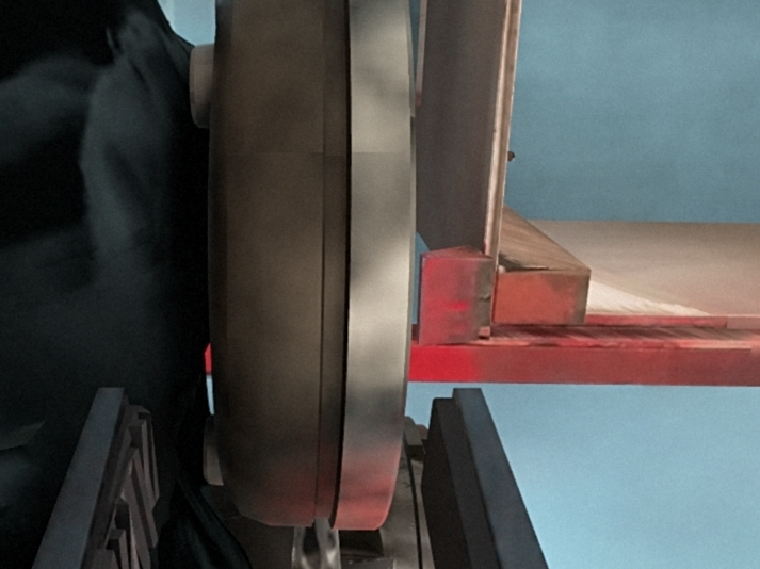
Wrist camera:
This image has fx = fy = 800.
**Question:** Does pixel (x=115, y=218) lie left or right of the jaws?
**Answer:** Left.

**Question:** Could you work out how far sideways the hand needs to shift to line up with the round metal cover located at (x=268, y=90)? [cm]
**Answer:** 0.3 centimeters left.

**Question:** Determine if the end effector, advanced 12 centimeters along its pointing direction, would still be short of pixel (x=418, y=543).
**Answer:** Nope.

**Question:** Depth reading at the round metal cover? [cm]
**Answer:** 11.3 centimeters.

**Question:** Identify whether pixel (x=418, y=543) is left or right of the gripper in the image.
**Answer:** Right.

